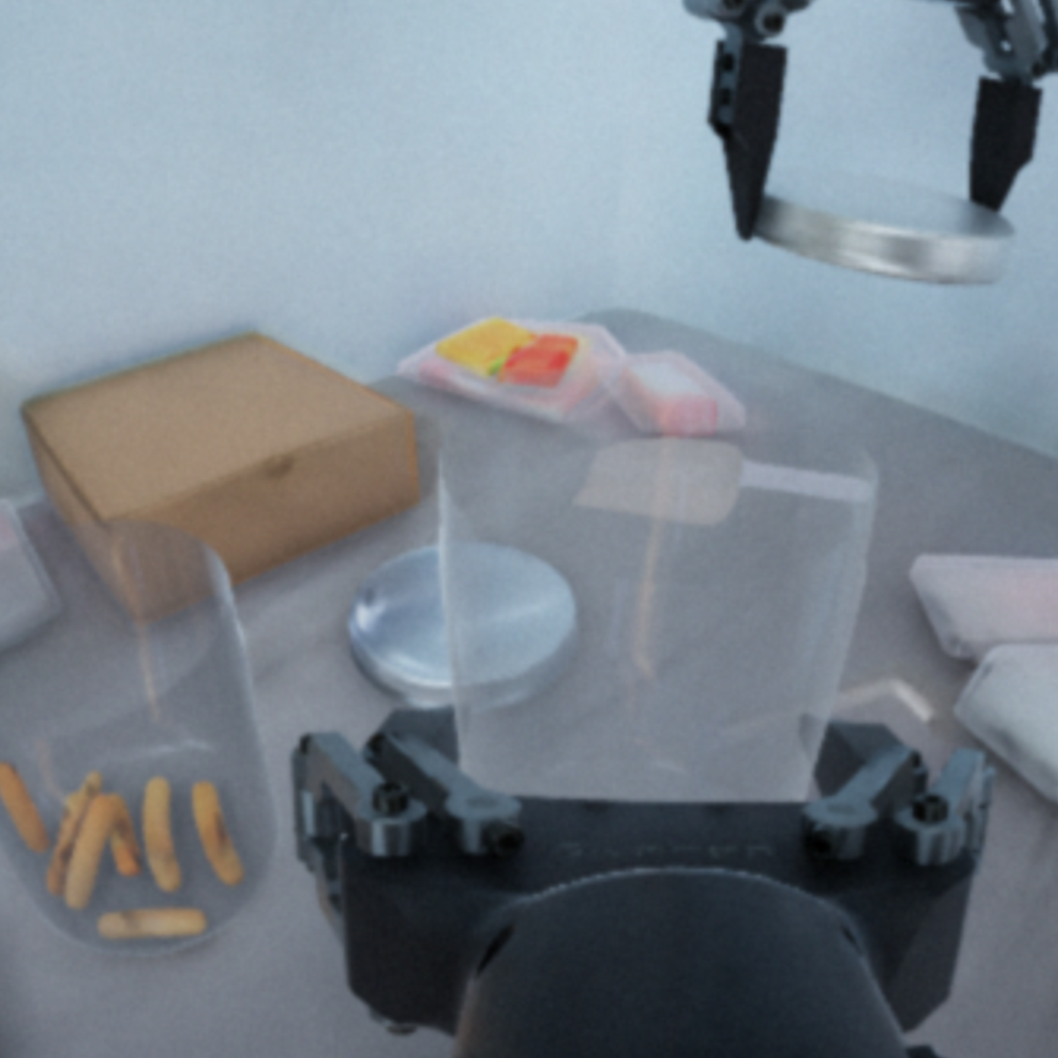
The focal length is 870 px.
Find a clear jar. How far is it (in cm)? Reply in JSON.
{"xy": [604, 652], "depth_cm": 14.2}
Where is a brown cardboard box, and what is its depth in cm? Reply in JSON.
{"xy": [273, 440], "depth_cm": 36.5}
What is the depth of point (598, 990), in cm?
6.4
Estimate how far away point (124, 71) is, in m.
0.373
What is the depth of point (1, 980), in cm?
17.3
